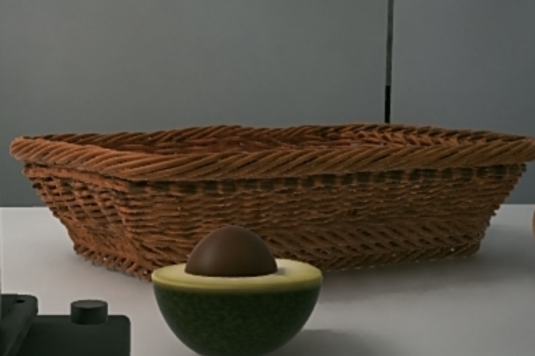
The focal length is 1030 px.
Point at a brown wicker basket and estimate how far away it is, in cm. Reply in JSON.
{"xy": [351, 197], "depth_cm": 56.3}
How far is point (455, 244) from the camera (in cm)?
61.5
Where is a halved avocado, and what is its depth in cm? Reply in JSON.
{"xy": [201, 295], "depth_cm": 36.4}
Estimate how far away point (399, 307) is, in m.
0.492
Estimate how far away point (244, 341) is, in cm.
37.3
